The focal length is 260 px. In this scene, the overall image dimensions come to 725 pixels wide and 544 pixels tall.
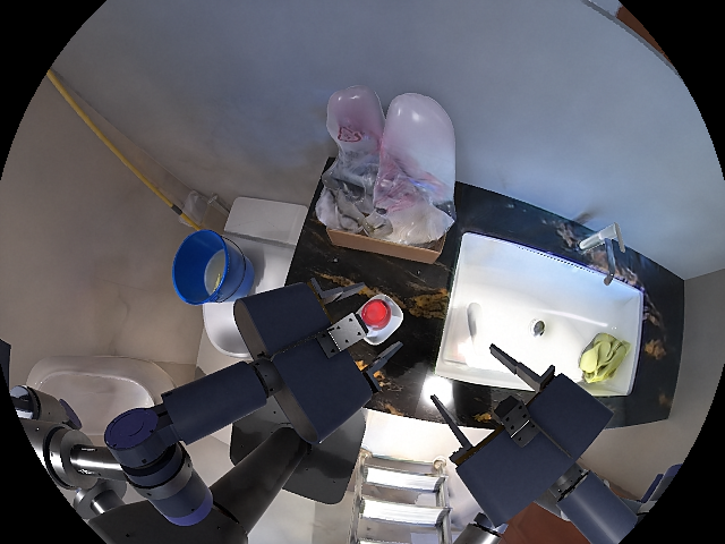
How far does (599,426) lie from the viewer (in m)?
0.134

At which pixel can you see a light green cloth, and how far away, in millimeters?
(603, 359), 534 millimeters

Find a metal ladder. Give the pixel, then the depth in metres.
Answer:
(393, 516), 0.747 metres

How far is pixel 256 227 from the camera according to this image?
3.360ft

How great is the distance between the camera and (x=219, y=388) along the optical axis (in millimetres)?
167

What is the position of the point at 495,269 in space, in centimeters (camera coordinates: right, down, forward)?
(35.2, -0.7, 61.8)

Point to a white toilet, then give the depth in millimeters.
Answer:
(266,227), 1019 millimeters

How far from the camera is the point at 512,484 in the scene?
0.148m

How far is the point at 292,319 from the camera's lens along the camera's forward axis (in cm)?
24.6

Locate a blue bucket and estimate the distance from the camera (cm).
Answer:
(201, 281), 90.0 cm

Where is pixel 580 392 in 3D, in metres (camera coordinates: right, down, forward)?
(0.219, 0.121, 0.172)

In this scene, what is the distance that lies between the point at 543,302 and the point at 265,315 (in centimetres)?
75.1

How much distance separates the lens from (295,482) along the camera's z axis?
855mm

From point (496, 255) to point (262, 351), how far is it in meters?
0.585

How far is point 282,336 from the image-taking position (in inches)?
8.98

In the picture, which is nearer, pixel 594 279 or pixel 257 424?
pixel 594 279

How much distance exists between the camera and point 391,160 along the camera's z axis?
1.357ft

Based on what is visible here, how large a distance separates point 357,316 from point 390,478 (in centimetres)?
124.5

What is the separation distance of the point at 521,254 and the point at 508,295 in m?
0.134

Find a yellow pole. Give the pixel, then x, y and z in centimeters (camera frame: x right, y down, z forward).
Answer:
(175,207), at (-82.5, -28.2, 90.0)

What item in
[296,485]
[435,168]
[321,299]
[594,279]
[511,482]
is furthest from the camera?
[296,485]

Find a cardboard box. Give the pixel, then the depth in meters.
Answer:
(390, 249), 0.524 meters

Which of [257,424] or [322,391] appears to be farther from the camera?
[257,424]
